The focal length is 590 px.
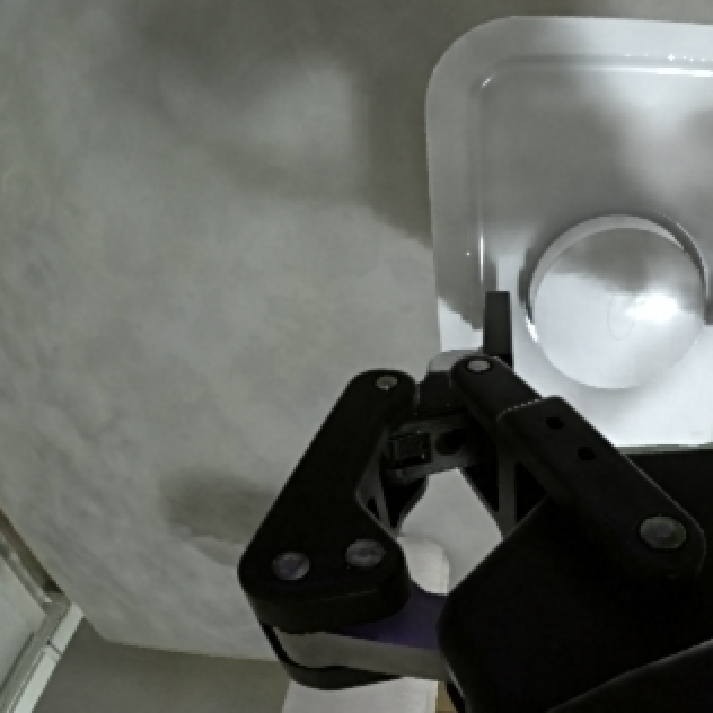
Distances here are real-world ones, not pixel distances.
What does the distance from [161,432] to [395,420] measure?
387 millimetres

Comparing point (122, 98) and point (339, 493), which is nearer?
point (339, 493)

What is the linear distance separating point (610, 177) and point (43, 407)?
49.5 centimetres

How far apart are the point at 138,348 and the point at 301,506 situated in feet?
1.201

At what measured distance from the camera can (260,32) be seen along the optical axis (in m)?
0.294

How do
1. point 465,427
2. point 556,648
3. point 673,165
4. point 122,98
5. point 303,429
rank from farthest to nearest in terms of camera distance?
point 303,429
point 122,98
point 673,165
point 465,427
point 556,648

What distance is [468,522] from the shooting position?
0.434 meters

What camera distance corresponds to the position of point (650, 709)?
0.116 ft

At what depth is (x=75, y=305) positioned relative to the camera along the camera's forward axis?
417mm

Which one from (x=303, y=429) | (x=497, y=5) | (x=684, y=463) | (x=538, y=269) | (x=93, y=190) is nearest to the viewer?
(x=684, y=463)

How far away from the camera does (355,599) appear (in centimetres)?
7.5

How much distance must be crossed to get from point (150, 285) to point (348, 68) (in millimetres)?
197

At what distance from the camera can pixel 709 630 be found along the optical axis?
0.058 meters

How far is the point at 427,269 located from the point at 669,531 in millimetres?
285

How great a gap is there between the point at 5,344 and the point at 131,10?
29.7 centimetres

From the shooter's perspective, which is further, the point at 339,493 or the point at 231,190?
the point at 231,190

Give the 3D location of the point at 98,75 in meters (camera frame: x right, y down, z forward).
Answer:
(-0.172, -0.169, 0.326)

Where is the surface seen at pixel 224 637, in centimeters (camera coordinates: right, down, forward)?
(-15.8, 30.6, 60.4)

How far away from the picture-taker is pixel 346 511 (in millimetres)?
87

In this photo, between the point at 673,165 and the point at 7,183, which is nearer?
the point at 673,165

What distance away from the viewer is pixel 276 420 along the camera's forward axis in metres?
0.423

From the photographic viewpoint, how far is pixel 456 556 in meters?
0.456

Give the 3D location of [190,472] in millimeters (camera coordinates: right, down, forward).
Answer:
(-138, 94, 473)
